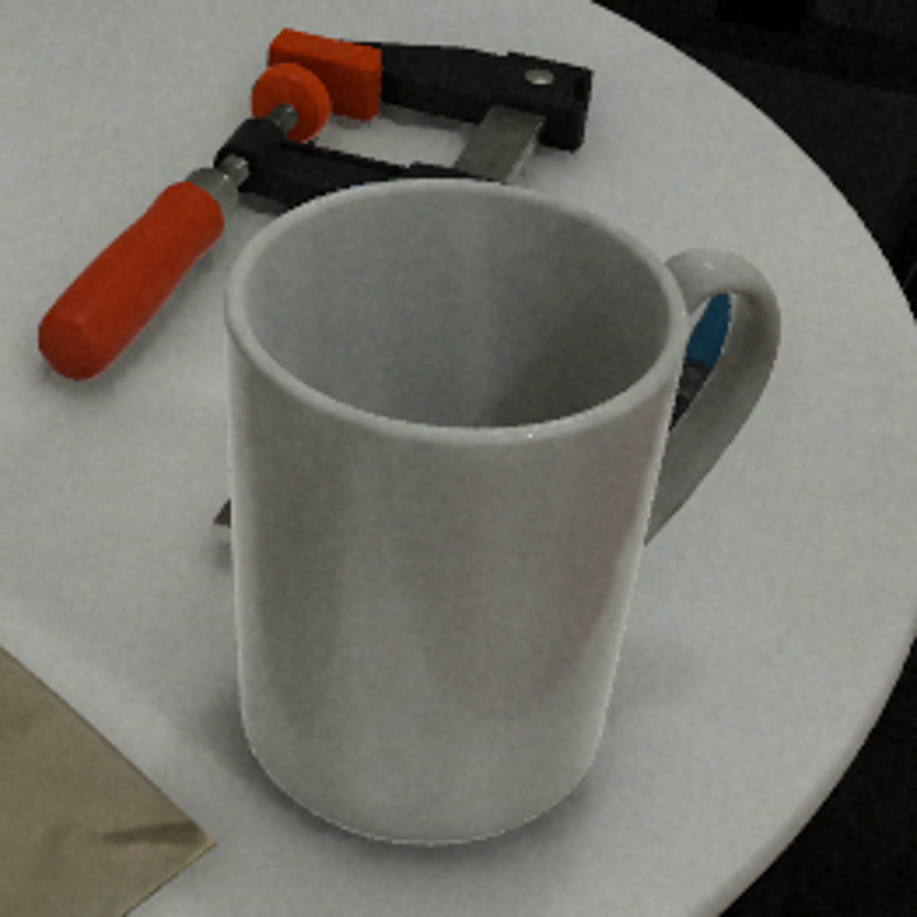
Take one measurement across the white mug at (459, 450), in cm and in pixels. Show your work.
True span ≈ 14.3 cm
Opposite edges: (342, 825), (541, 192)
Span in the image = √((541 − 342)² + (825 − 192)²) = 664 px
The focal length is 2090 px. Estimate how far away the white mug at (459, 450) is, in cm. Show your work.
Distance from the camera = focal length × true span ÷ span in the image = 2090 × 14.3 ÷ 664 = 45.0 cm
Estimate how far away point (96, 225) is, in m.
0.65
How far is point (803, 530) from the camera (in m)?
0.54
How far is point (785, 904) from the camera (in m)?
1.38
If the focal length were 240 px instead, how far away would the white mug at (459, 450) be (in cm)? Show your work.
Distance from the camera = focal length × true span ÷ span in the image = 240 × 14.3 ÷ 664 = 5.2 cm
